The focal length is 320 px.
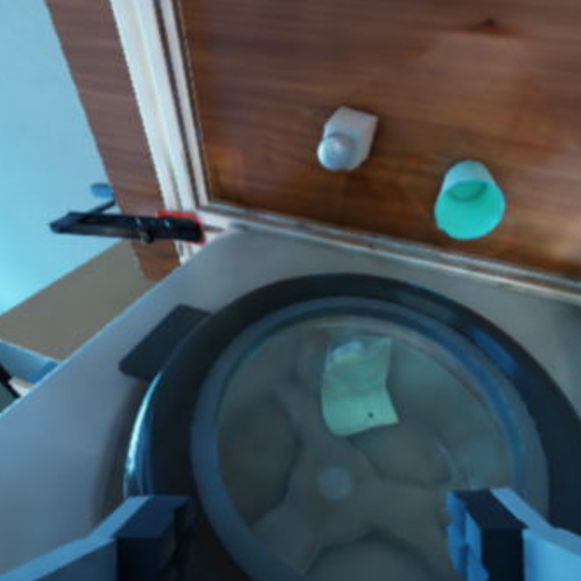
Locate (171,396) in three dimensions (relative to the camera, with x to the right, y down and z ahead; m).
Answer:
(-0.059, 0.057, 0.175)

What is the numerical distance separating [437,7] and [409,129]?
0.080 meters

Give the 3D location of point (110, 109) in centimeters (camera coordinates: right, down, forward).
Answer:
(-19.2, -19.9, 39.6)

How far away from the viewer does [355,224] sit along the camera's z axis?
356 millimetres

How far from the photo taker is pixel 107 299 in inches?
22.70

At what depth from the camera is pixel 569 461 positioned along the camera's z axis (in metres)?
0.141

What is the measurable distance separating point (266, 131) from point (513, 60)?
0.216m

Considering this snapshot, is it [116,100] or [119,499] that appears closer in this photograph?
[119,499]

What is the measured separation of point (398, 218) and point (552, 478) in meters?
0.254

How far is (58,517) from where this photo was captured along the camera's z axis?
0.155m

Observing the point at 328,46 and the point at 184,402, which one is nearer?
the point at 184,402

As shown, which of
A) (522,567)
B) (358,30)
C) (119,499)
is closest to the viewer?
(522,567)

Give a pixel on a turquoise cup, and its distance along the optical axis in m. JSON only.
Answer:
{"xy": [464, 184], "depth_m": 0.286}

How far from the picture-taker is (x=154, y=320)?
25.6cm

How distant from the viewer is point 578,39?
0.688ft

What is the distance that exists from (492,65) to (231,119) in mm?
237

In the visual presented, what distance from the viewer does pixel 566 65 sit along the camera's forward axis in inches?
8.62

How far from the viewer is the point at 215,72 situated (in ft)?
1.067
